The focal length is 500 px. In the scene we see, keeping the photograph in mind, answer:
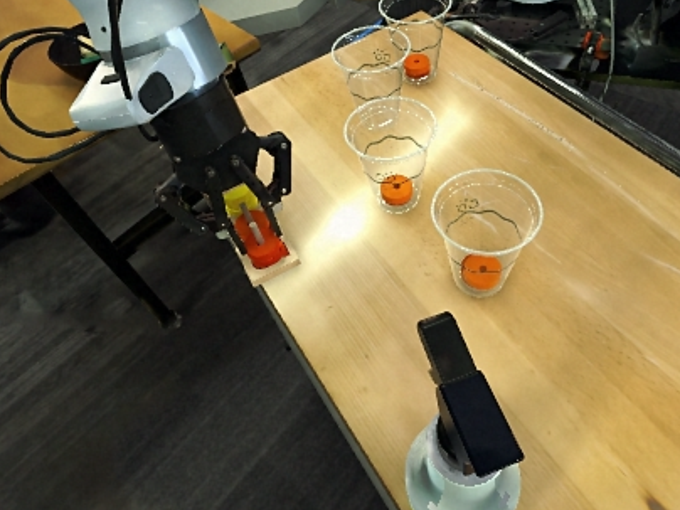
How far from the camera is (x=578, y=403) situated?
424 millimetres

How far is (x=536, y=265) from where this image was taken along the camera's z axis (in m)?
0.503

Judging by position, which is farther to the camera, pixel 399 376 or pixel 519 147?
pixel 519 147

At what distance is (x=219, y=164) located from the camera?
1.549 ft

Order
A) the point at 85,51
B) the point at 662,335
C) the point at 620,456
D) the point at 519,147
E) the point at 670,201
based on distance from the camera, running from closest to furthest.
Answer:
1. the point at 620,456
2. the point at 662,335
3. the point at 670,201
4. the point at 519,147
5. the point at 85,51

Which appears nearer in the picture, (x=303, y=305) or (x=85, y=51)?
(x=303, y=305)

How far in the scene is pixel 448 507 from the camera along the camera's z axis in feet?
0.902

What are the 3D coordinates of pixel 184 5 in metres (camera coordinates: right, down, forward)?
(-0.118, -0.189, 0.381)

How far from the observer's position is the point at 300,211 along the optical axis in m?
0.595

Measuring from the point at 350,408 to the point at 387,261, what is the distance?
0.156 metres

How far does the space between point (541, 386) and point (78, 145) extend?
44.7 centimetres

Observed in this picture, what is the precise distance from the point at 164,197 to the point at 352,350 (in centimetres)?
22.3

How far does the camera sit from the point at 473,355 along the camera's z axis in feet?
1.517

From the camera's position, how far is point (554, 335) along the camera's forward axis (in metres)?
0.459

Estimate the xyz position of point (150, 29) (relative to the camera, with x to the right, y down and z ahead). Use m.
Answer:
(-0.137, -0.165, 0.369)

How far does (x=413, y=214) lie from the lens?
0.565 metres

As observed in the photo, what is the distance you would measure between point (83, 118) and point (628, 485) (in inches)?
19.46

